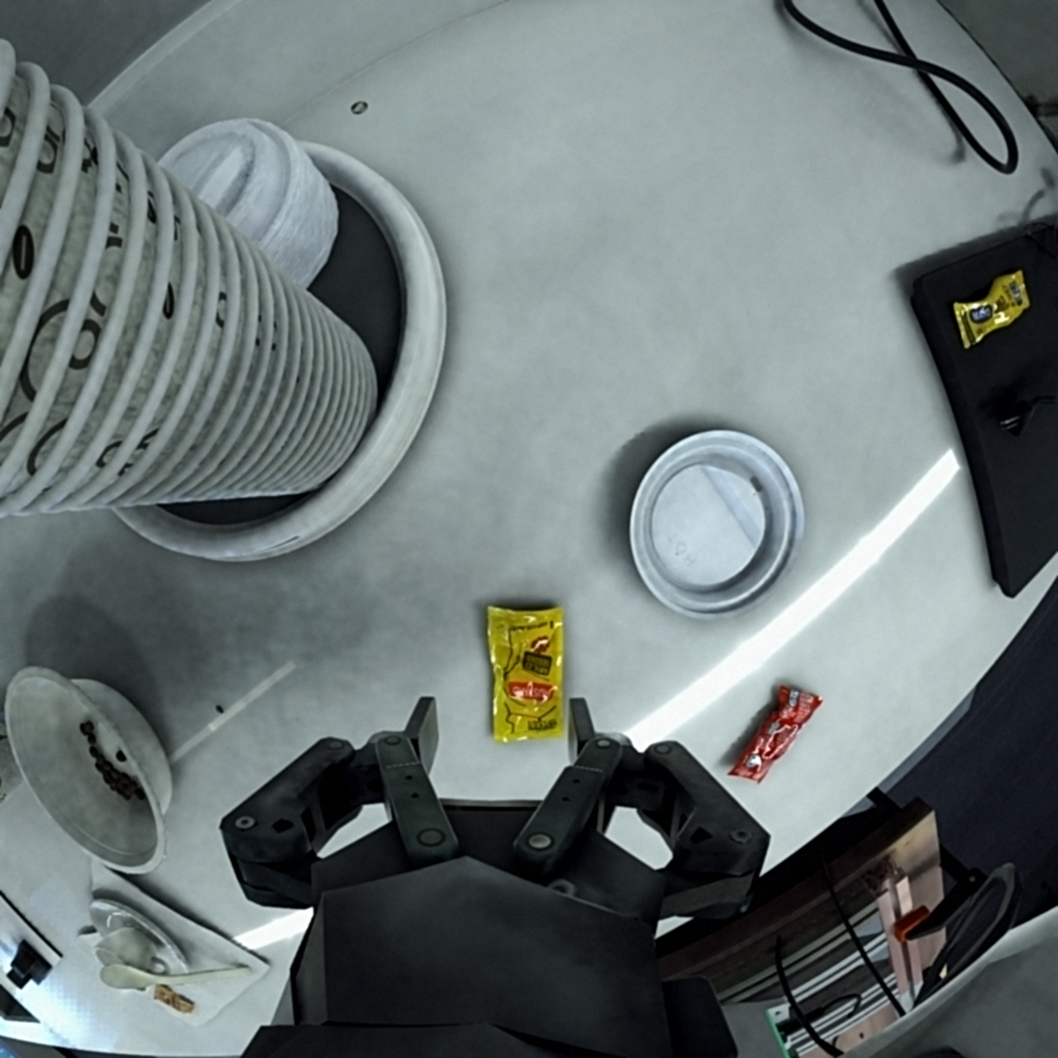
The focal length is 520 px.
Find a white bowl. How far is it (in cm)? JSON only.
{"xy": [46, 717], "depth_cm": 23.8}
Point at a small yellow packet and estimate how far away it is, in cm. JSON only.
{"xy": [529, 683], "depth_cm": 25.6}
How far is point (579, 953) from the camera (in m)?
0.061
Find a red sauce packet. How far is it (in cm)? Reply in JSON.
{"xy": [780, 726], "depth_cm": 26.4}
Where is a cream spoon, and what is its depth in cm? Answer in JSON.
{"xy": [188, 976], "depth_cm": 25.4}
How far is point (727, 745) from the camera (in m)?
0.272
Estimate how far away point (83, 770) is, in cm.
25.8
